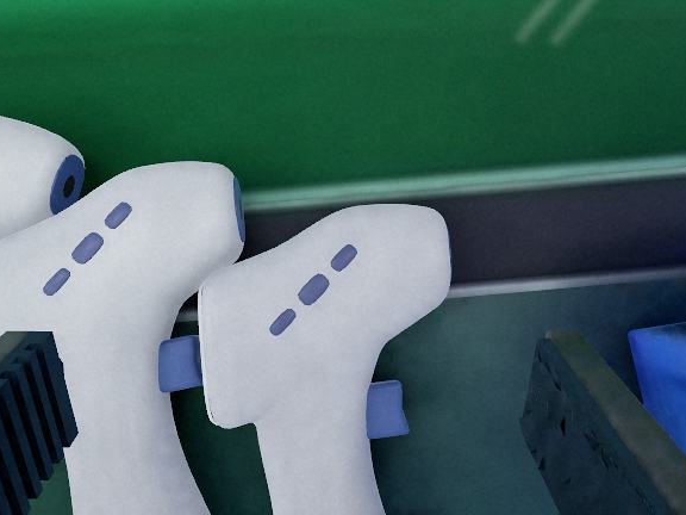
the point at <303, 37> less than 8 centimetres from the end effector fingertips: No.
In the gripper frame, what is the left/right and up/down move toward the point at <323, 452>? Right by 0.5 centimetres, down by 5.5 centimetres.
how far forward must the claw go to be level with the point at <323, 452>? 3.8 centimetres.
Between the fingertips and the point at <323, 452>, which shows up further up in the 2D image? The fingertips.
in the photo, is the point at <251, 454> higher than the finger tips No.
